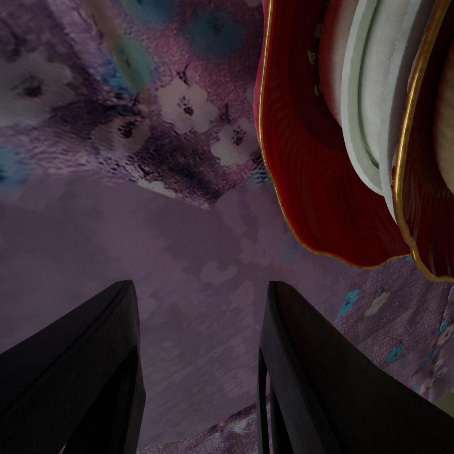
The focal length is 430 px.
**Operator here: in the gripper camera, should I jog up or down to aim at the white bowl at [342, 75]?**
up

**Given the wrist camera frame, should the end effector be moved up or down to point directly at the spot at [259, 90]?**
up

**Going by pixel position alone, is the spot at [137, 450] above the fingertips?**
no

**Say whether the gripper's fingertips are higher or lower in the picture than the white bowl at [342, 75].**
lower

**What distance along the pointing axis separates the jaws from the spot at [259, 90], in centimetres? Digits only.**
8.4

